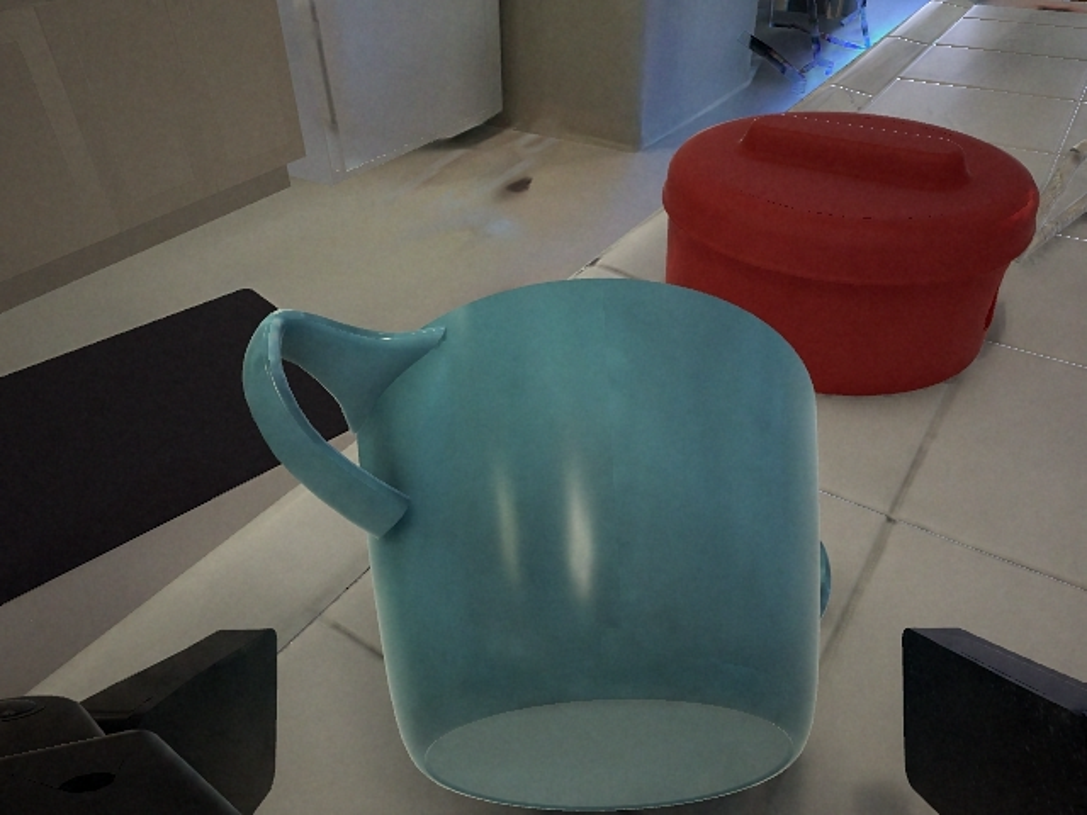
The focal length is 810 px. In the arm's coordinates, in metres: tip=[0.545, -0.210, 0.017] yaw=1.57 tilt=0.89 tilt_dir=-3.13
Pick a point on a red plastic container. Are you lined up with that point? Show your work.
Red plastic container: pixel (921, 216)
Going straight down, the gripper lands at: (584, 741)
Gap right in the picture ≈ 0.107 m
Gap up in the picture ≈ 0.153 m
Picture right, in the arm's axes = (cos(yaw), sin(yaw)) = (cos(1.57), sin(1.57)) = (0.001, 1.000)
Picture up, in the arm's axes = (-sin(yaw), cos(yaw)) = (-1.000, 0.001)
Move = gap right * picture right + gap up * picture up = 0.107 * (0.001, 1.000) + 0.153 * (-1.000, 0.001) = (-0.153, 0.107) m
Goal = tip + move = (0.545, -0.210) + (-0.153, 0.107) = (0.392, -0.103) m
Distance to move = sqrt((-0.153)^2 + 0.107^2) = 0.187 m
Lined up (within 0.02 m)? 0.187 >= 0.02, so no
